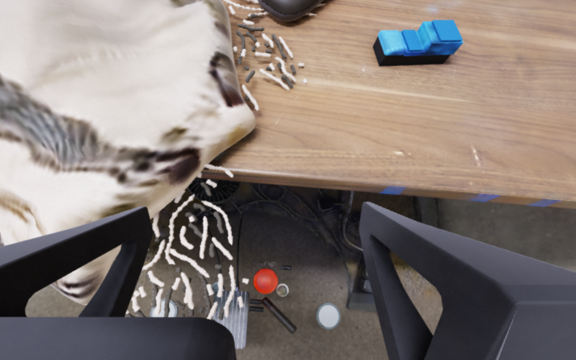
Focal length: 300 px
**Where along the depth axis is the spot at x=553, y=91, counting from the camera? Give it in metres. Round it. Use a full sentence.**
Measured from the camera, the spot at x=553, y=91 is 0.37 m away.

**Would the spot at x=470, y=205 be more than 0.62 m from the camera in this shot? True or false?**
true

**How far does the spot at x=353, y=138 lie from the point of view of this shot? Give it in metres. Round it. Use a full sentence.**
From the look of it, the spot at x=353, y=138 is 0.31 m from the camera.

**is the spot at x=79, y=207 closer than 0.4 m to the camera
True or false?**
true

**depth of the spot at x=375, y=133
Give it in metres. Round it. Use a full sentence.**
The distance between the lens and the spot at x=375, y=133 is 0.31 m.

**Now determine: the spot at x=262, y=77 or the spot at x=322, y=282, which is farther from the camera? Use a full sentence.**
Ranking the spot at x=262, y=77 and the spot at x=322, y=282 by depth, the farther comes out as the spot at x=322, y=282.

